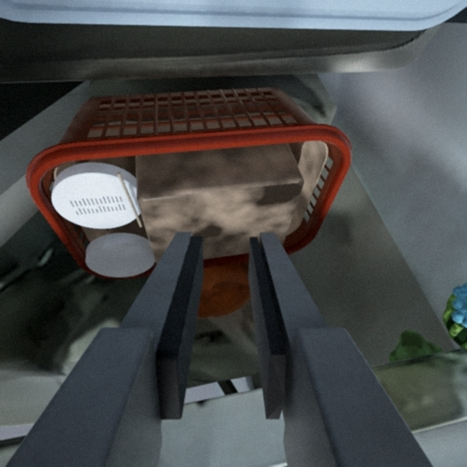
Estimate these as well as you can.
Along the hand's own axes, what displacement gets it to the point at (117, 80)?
0.088 m left, 0.062 m up and 0.205 m forward
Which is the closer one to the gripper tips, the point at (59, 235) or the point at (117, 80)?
the point at (59, 235)
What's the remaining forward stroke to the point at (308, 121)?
0.141 m
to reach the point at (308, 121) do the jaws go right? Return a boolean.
true
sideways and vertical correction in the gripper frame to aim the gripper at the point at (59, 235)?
0.116 m left and 0.041 m down
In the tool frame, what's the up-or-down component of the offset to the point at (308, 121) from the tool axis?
0.032 m up
